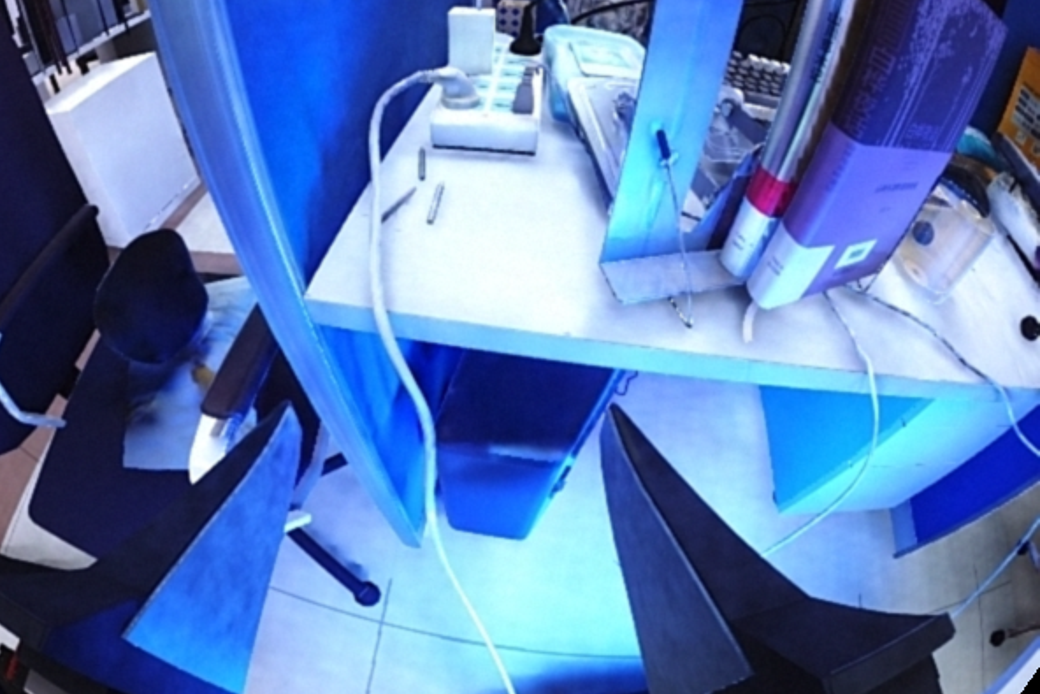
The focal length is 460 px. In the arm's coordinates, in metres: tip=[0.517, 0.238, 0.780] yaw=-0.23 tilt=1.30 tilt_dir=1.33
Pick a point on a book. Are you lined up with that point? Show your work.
Book: at (912, 116)
Going straight down, the gripper lands at: (470, 612)
Gap right in the picture ≈ 0.220 m
Gap up in the picture ≈ 0.114 m
Picture right, in the arm's axes = (cos(yaw), sin(yaw)) = (cos(-0.23), sin(-0.23)) = (0.974, -0.228)
Picture up, in the arm's axes = (-sin(yaw), cos(yaw)) = (0.228, 0.974)
Move = gap right * picture right + gap up * picture up = 0.220 * (0.974, -0.228) + 0.114 * (0.228, 0.974) = (0.240, 0.061) m
Target = tip + move = (0.517, 0.238) + (0.240, 0.061) = (0.757, 0.299) m
Length of the move = sqrt(0.240^2 + 0.061^2) = 0.248 m
Lined up (within 0.02 m)? 0.248 >= 0.02, so no
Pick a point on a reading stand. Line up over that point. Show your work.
Reading stand: at (684, 74)
Going straight down, the gripper lands at: (470, 612)
Gap right in the picture ≈ 0.099 m
Gap up in the picture ≈ 0.143 m
Picture right, in the arm's axes = (cos(yaw), sin(yaw)) = (cos(-0.23), sin(-0.23)) = (0.974, -0.228)
Picture up, in the arm's axes = (-sin(yaw), cos(yaw)) = (0.228, 0.974)
Move = gap right * picture right + gap up * picture up = 0.099 * (0.974, -0.228) + 0.143 * (0.228, 0.974) = (0.129, 0.117) m
Target = tip + move = (0.517, 0.238) + (0.129, 0.117) = (0.646, 0.355) m
Length of the move = sqrt(0.129^2 + 0.117^2) = 0.174 m
Already lined up (within 0.02 m)? 0.174 >= 0.02, so no
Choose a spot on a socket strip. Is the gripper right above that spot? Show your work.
Socket strip: at (489, 102)
Going straight down, the gripper lands at: (470, 612)
Gap right in the picture ≈ 0.017 m
Gap up in the picture ≈ 0.338 m
Picture right, in the arm's axes = (cos(yaw), sin(yaw)) = (cos(-0.23), sin(-0.23)) = (0.974, -0.228)
Picture up, in the arm's axes = (-sin(yaw), cos(yaw)) = (0.228, 0.974)
Move = gap right * picture right + gap up * picture up = 0.017 * (0.974, -0.228) + 0.338 * (0.228, 0.974) = (0.094, 0.325) m
Target = tip + move = (0.517, 0.238) + (0.094, 0.325) = (0.611, 0.563) m
Length of the move = sqrt(0.094^2 + 0.325^2) = 0.338 m
Lined up (within 0.02 m)? 0.338 >= 0.02, so no
